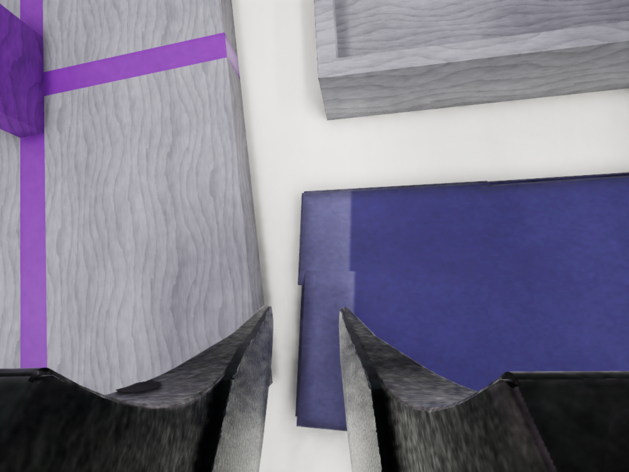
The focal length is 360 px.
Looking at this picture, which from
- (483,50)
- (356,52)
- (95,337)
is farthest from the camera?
(356,52)

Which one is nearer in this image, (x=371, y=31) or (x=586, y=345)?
(x=586, y=345)

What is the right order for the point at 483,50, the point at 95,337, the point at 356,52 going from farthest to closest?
the point at 356,52
the point at 95,337
the point at 483,50

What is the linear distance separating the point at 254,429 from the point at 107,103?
0.568 ft

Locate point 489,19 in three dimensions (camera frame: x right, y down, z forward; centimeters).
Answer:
(8.8, -10.9, 18.1)

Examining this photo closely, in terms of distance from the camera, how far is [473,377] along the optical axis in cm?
15.4

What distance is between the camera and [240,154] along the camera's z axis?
177 millimetres

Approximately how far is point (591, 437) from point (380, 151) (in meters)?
0.17

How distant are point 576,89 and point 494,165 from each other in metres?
0.05

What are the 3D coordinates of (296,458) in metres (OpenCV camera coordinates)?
(-0.008, 0.103, 0.168)

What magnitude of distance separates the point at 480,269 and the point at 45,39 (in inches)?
9.98

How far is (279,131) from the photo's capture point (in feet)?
0.63

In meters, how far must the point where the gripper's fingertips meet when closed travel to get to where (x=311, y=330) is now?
0.04

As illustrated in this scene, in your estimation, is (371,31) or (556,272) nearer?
(556,272)

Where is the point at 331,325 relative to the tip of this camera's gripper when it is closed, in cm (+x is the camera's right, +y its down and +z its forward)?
(1.0, 1.7, 3.3)

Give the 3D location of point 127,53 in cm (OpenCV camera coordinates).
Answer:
(-9.7, -9.5, 18.7)

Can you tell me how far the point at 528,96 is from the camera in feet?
0.57

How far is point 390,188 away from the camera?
172 millimetres

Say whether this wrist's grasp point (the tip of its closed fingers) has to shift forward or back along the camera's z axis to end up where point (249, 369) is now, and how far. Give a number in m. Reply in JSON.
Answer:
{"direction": "back", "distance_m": 0.042}

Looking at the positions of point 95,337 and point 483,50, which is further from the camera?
point 95,337

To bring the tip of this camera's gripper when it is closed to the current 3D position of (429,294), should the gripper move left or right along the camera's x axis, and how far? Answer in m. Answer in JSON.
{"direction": "right", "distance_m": 0.054}

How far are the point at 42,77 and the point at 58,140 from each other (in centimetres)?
3.8

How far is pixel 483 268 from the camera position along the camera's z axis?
160 mm

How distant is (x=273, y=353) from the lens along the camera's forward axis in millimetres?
176

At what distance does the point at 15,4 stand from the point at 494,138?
0.27m

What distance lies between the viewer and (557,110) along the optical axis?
0.17m

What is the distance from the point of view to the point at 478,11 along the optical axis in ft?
0.60
